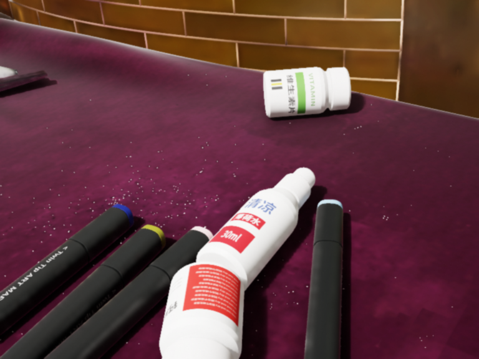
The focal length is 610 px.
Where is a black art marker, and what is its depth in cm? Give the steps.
Pixel: (327, 325)
Endpoints: (310, 278), (341, 281)
Size in pixels = √((341 − 310)² + (281 − 278)²) = 31 px
Physical size ≈ 1.4 cm
Distance from the camera = focal length × physical size / size in pixels = 610 × 1.4 / 31 = 27.5 cm
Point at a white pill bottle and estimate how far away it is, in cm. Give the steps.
Pixel: (307, 82)
Endpoints: (263, 94), (331, 89)
Size in pixels = √((331 − 263)² + (94 − 89)²) = 68 px
Physical size ≈ 5.1 cm
Distance from the camera = focal length × physical size / size in pixels = 610 × 5.1 / 68 = 45.8 cm
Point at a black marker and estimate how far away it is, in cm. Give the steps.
Pixel: (74, 250)
Endpoints: (49, 253), (69, 278)
Size in pixels = √((69 − 49)² + (278 − 253)²) = 32 px
Physical size ≈ 1.6 cm
Distance from the camera = focal length × physical size / size in pixels = 610 × 1.6 / 32 = 30.5 cm
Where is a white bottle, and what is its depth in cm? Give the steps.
Pixel: (267, 209)
Endpoints: (231, 217), (275, 252)
Size in pixels = √((275 − 231)² + (252 − 217)²) = 56 px
Physical size ≈ 2.8 cm
Distance from the camera = focal length × physical size / size in pixels = 610 × 2.8 / 56 = 30.5 cm
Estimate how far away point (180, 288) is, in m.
0.256
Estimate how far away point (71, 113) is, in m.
0.485
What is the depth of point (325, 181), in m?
0.377
